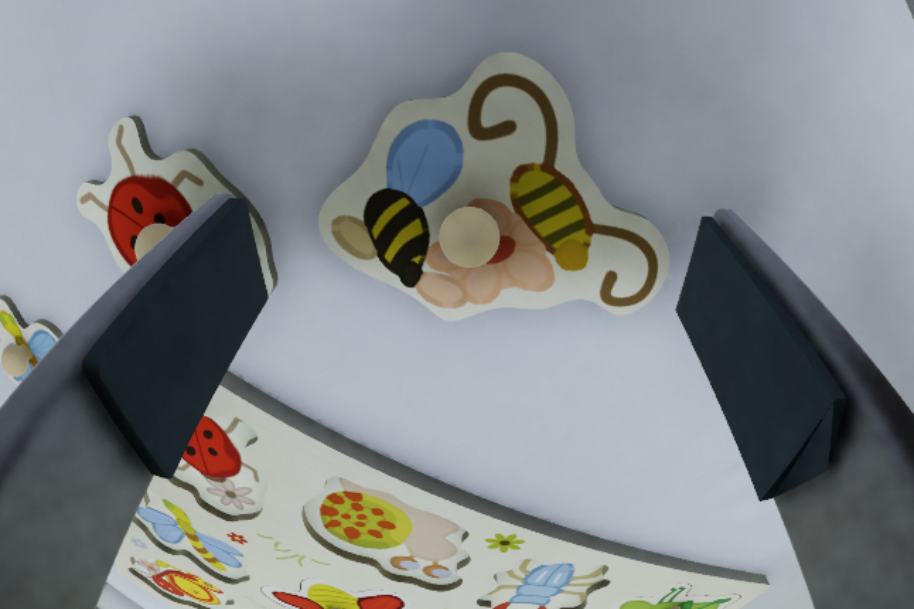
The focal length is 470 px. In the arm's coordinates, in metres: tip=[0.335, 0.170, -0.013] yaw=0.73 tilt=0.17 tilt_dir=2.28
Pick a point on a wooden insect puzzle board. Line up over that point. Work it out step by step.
Wooden insect puzzle board: pixel (234, 475)
Going straight down, the gripper lands at: (471, 235)
Gap right in the picture ≈ -0.081 m
Gap up in the picture ≈ -0.094 m
Picture right, in the arm's axes = (cos(yaw), sin(yaw)) = (cos(0.73), sin(0.73)) = (0.745, 0.667)
Picture up, in the arm's axes = (-sin(yaw), cos(yaw)) = (-0.667, 0.745)
Move = gap right · picture right + gap up · picture up = -0.081 · (0.745, 0.667) + (-0.094) · (-0.667, 0.745) = (0.002, -0.124) m
New position = tip + move = (0.335, 0.170) + (0.002, -0.124) = (0.337, 0.046) m
Distance to move = √(0.002² + (-0.124)²) = 0.124 m
Lined up already (within 0.02 m)? 0.124 ≥ 0.02, so no
